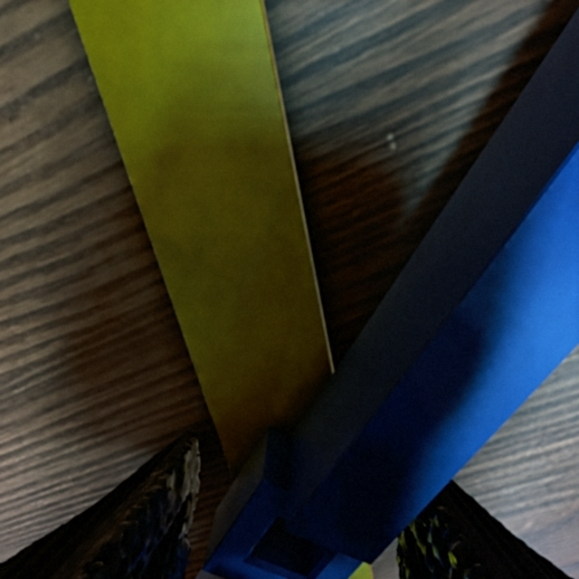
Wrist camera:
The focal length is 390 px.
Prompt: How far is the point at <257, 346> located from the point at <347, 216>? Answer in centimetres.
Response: 3.0cm

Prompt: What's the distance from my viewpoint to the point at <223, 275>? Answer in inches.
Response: 2.7in

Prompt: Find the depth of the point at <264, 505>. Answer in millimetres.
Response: 70mm

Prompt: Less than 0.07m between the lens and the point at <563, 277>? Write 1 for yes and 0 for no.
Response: 1

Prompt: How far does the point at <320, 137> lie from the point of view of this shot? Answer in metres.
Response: 0.069m

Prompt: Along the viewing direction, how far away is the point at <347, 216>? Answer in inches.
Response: 2.9in

